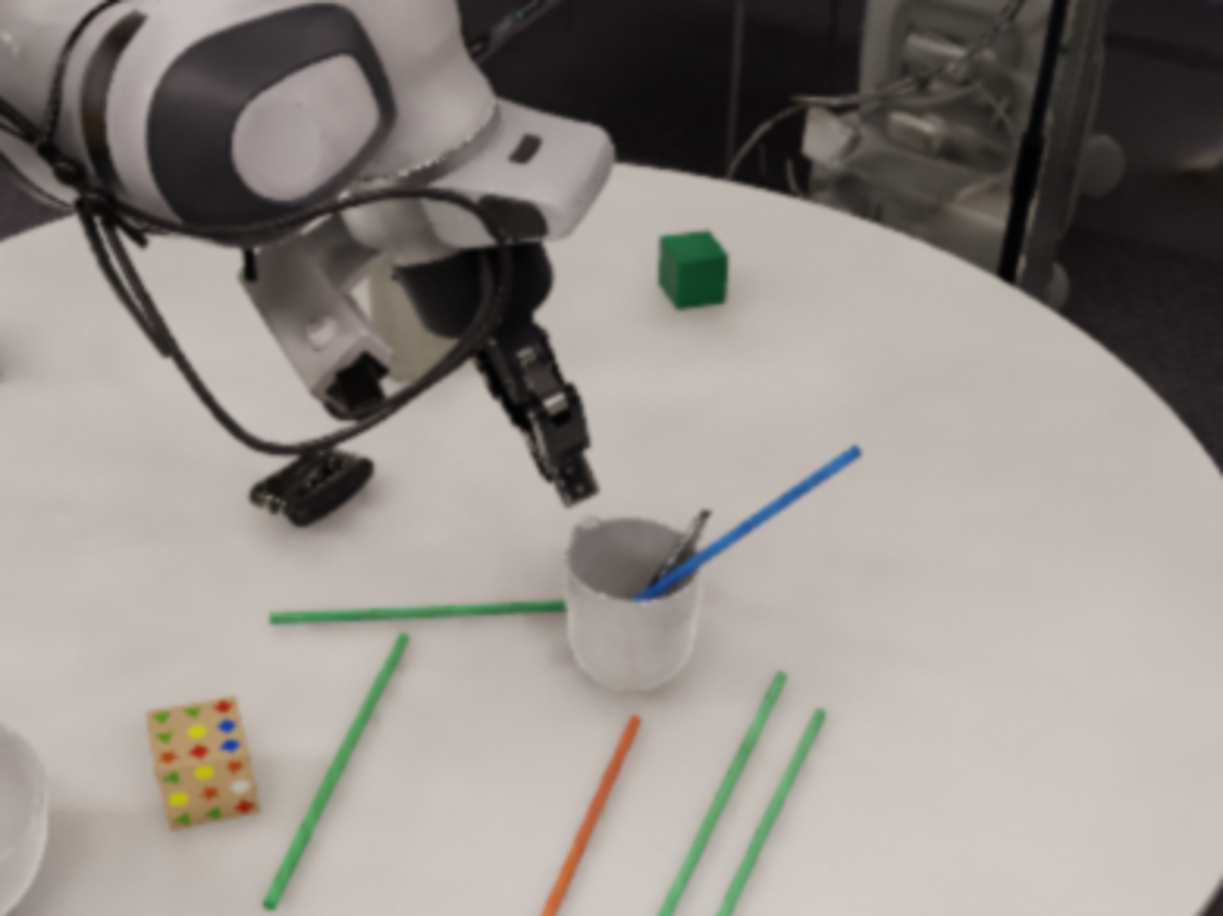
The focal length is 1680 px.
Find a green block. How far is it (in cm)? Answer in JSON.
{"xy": [688, 265], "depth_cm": 151.0}
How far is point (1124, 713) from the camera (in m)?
1.214
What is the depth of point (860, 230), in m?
1.687
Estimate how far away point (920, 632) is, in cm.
125.4
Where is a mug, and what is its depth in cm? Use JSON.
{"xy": [603, 588], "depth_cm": 118.4}
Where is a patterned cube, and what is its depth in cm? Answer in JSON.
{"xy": [211, 732], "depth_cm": 102.7}
